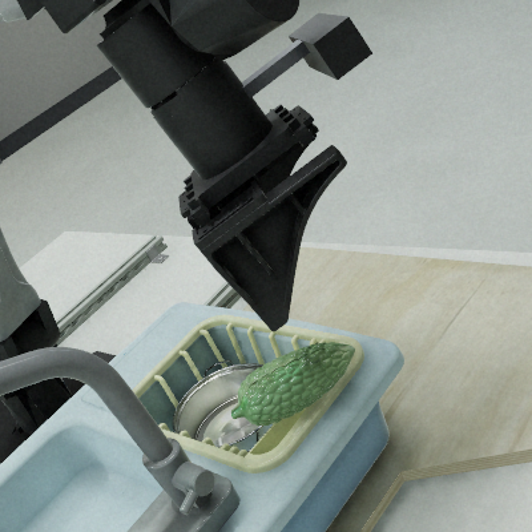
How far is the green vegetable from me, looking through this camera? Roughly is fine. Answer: Roughly 22 inches.
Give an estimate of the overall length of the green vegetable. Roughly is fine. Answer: around 4 inches
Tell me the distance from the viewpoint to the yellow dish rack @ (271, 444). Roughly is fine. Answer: Looks like 23 inches.
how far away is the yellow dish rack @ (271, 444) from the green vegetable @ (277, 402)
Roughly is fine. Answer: Approximately 2 inches.
